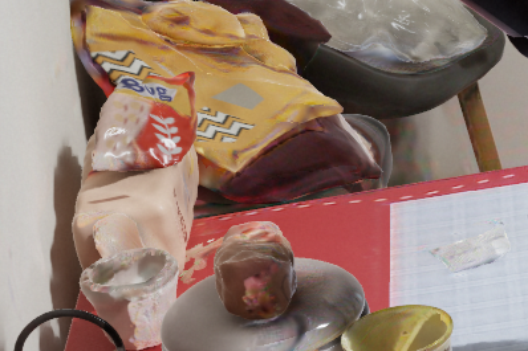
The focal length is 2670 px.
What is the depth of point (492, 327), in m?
2.60
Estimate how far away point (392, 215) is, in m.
2.88
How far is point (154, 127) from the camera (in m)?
2.90
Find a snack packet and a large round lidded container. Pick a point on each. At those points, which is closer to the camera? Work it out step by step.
Snack packet: at (149, 129), depth ≈ 289.4 cm
Large round lidded container: at (202, 333), depth ≈ 246.1 cm
Depths: 246.1 < 289.4
Closer to the camera: large round lidded container
